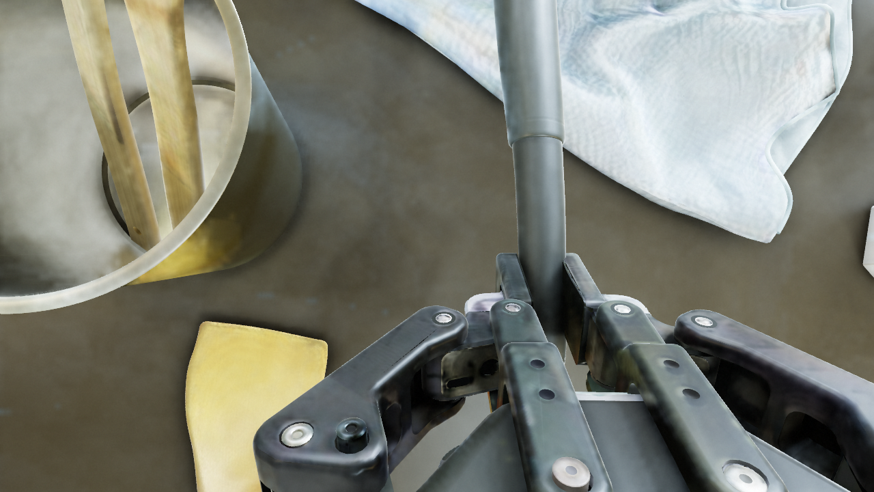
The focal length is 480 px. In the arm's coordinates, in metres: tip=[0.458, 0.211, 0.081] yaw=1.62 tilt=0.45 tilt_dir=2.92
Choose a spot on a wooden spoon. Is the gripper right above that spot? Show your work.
Wooden spoon: pixel (123, 143)
Spot straight below the gripper: (464, 272)
Offset right in the image ≈ -0.175 m
Offset up in the image ≈ 0.059 m
Image right, in the arm's axes = (cos(yaw), sin(yaw)) = (cos(1.62), sin(1.62)) = (-0.049, 0.999)
Image up, in the arm's axes = (-sin(yaw), cos(yaw)) = (-0.999, -0.049)
Move = offset right · image right + offset up · image up = -0.175 · (-0.049, 0.999) + 0.059 · (-0.999, -0.049) = (-0.050, -0.178) m
Target = tip + move = (0.458, 0.211) + (-0.050, -0.178) = (0.408, 0.033) m
Distance to move = √((-0.050)² + (-0.178)²) = 0.185 m
Lined up (within 0.02 m)? 0.185 ≥ 0.02, so no
